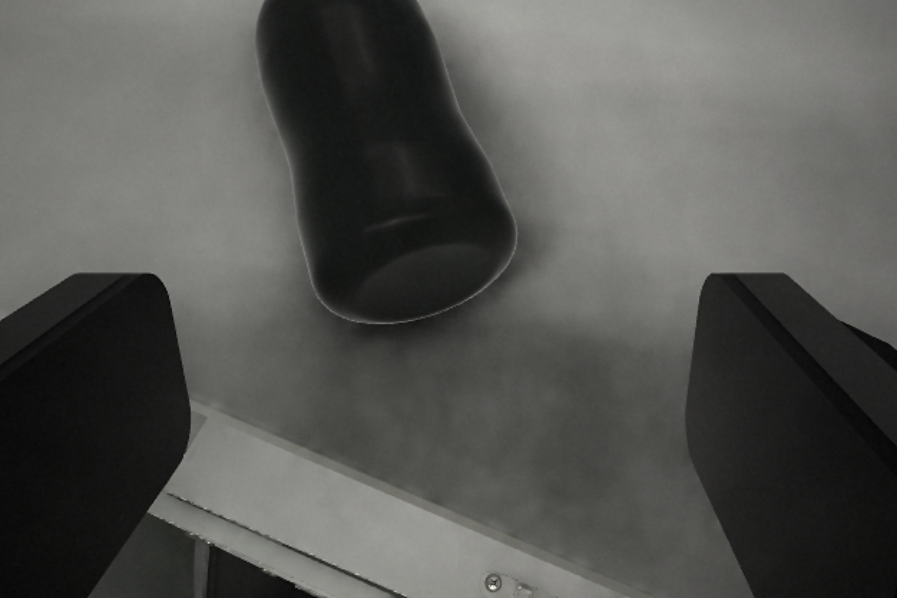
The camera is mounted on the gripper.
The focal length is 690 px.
**Question:** How far is the dark bottle at [389, 108] from the end effector fingertips, in meters? Roughly is fine. Leave out the unit.
**Answer:** 0.04

**Question:** Is 0.1 meters more than the distance from the fingertips to the point at [576, 521]?
**Answer:** yes

**Question:** Determine whether the gripper is lined up with the point at [654, 273] to a tolerance of 0.02 meters.
**Answer:** no

